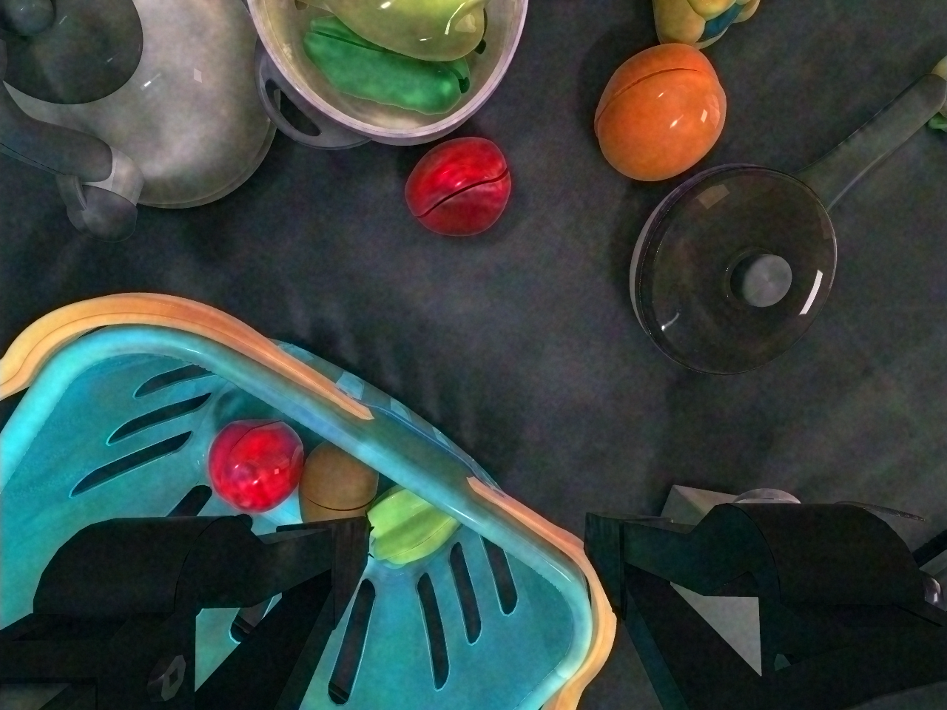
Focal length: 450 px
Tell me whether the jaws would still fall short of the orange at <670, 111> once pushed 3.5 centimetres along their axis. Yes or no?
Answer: Yes.
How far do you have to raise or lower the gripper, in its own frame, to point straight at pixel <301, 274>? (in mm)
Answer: You'd move 111 millimetres up.
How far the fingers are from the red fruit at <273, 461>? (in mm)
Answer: About 163 millimetres.
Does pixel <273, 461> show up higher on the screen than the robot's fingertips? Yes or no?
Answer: Yes.
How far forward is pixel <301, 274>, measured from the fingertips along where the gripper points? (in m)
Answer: That'd be 0.129 metres.
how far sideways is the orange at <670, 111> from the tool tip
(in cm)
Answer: Should be 8.8 centimetres to the right.
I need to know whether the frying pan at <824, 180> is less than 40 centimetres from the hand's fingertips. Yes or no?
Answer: Yes.
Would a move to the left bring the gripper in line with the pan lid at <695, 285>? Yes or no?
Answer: No.
